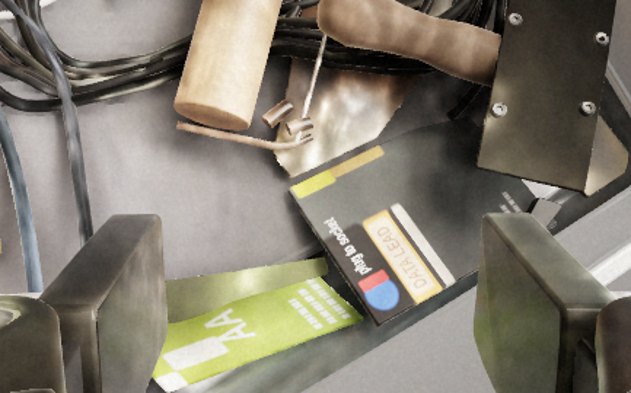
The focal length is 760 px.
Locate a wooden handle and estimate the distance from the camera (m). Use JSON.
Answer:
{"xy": [238, 69], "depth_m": 0.317}

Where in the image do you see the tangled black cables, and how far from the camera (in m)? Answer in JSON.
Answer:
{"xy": [108, 77], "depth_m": 0.336}

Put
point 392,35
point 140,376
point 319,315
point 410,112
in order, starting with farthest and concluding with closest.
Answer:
point 410,112 > point 319,315 > point 392,35 > point 140,376

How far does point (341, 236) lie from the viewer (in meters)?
0.336

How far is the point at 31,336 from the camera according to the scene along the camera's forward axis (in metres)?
0.064

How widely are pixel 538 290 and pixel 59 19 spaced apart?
0.307m

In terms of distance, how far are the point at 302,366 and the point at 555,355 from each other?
0.848 ft

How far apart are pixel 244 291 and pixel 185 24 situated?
0.416 feet

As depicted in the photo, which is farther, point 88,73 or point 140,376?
point 88,73

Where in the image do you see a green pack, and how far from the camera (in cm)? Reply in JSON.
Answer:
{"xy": [295, 309], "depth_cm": 33.3}

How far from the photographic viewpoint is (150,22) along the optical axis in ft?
1.148

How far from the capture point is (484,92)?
1.231 ft

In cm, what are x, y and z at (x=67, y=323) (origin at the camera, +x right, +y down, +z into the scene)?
(-2.5, 1.3, 7.7)

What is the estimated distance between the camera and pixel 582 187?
304 mm

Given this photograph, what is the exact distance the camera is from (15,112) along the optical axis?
0.332 meters

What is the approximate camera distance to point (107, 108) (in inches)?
13.37

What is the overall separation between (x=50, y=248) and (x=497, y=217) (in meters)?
0.258

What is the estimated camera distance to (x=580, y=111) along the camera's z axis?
310 mm

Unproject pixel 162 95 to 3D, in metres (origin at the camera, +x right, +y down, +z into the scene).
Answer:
(-0.070, -0.046, 0.345)

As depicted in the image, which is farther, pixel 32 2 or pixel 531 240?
pixel 32 2
